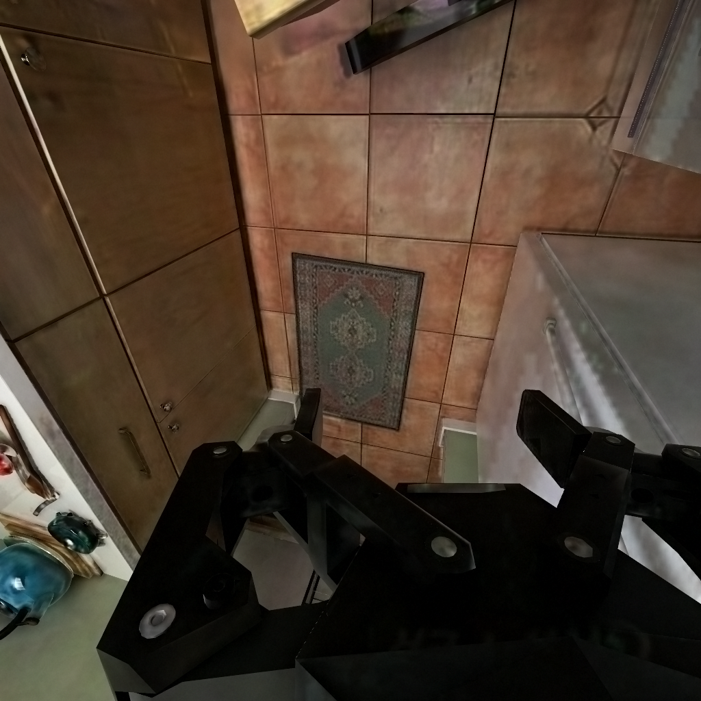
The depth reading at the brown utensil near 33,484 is 830 mm.
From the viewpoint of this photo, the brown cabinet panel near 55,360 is 728 mm away.
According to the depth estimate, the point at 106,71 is 742 mm from the camera.
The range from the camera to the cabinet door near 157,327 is 975 mm.
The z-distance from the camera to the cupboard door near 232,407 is 1418 mm.
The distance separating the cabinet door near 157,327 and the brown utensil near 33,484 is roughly 448 mm.
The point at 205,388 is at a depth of 1229 mm.
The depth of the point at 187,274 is 1064 mm.
